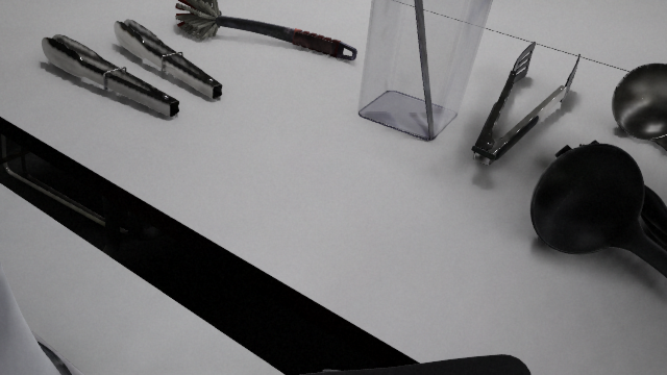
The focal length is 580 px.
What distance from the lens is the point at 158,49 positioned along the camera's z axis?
721mm

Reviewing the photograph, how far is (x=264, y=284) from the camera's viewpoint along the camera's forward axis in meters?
0.427

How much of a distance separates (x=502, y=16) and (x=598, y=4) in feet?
1.126

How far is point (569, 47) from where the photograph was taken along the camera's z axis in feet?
3.255

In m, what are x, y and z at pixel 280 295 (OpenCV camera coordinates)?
(-0.038, 0.078, 0.421)

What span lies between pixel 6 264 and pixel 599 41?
101.7 centimetres

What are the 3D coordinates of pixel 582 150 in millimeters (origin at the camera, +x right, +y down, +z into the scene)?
(205, -31, 481)

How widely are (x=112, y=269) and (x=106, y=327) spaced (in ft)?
0.170

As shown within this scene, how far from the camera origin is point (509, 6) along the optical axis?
1.179 m

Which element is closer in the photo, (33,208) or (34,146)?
(33,208)

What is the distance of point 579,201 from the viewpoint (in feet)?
1.673

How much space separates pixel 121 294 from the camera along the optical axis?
361 mm

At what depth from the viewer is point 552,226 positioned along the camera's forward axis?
503 millimetres

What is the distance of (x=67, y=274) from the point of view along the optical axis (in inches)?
14.57

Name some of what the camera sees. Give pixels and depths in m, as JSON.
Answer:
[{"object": "clear plastic container", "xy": [425, 50], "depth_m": 0.581}, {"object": "black ladle", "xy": [589, 197], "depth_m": 0.507}, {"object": "dish brush", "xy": [203, 14], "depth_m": 0.793}]

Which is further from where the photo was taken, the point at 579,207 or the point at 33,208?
the point at 579,207

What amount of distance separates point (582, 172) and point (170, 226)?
350mm

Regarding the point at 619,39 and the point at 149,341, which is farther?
the point at 619,39
